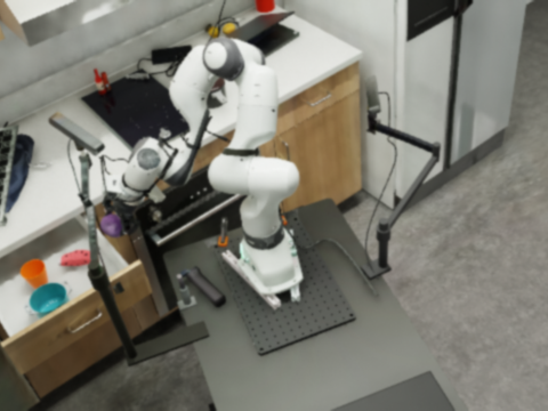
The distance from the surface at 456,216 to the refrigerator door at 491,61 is 73 centimeters.
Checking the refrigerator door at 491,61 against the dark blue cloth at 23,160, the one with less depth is the dark blue cloth.
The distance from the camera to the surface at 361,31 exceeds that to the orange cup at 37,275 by 54 centimeters.
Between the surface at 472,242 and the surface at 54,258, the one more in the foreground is the surface at 54,258.
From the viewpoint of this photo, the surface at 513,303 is 292 centimeters away.
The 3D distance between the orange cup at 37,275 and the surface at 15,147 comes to 46 centimeters.
